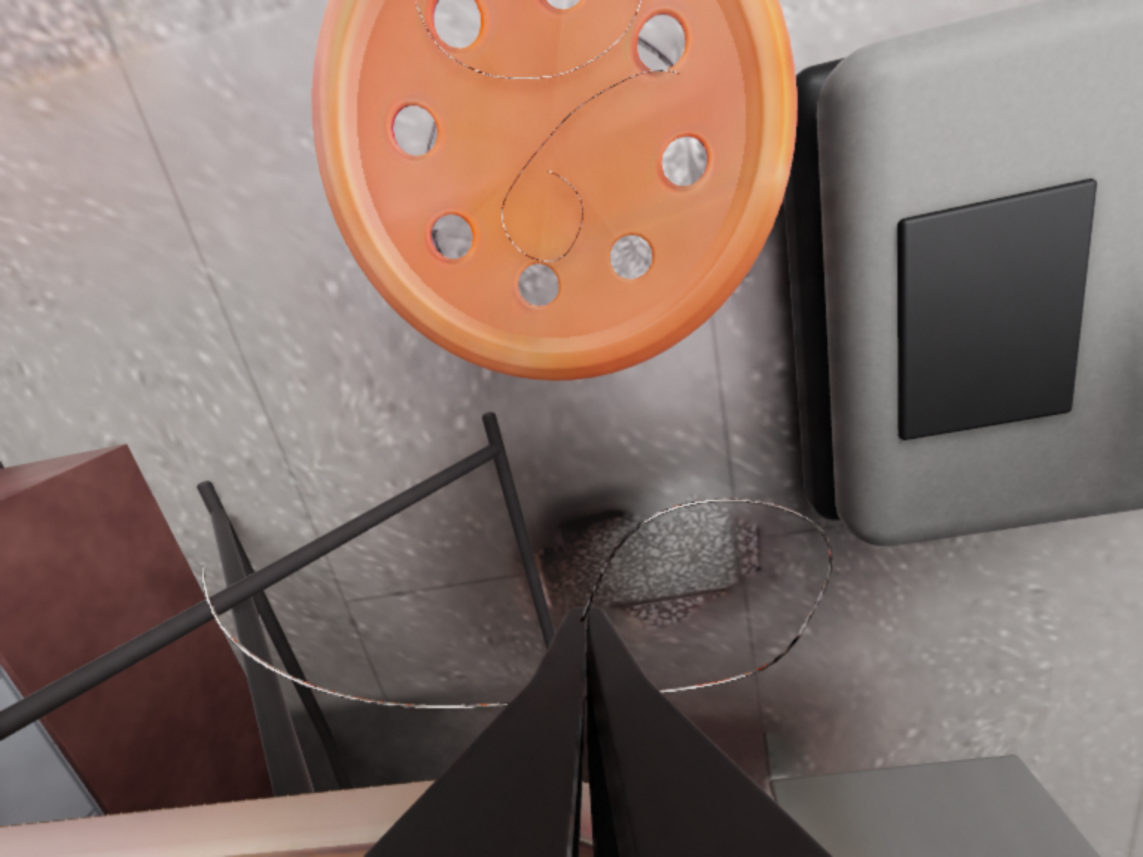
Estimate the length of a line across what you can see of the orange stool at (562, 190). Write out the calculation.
Real size ≈ 27.2 cm
Edge pixels: (324, 190), (784, 190)
Size in pixels = 784 - 324 = 460 px
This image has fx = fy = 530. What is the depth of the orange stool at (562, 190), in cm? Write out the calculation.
Distance from the camera = focal length × real size / size in pixels = 530 × 27.2 / 460 = 31.3 cm
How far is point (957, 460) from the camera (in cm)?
50.6
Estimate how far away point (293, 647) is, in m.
0.859
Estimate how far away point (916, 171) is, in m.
0.424
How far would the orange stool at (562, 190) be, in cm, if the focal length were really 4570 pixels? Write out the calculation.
Distance from the camera = focal length × real size / size in pixels = 4570 × 27.2 / 460 = 270.2 cm
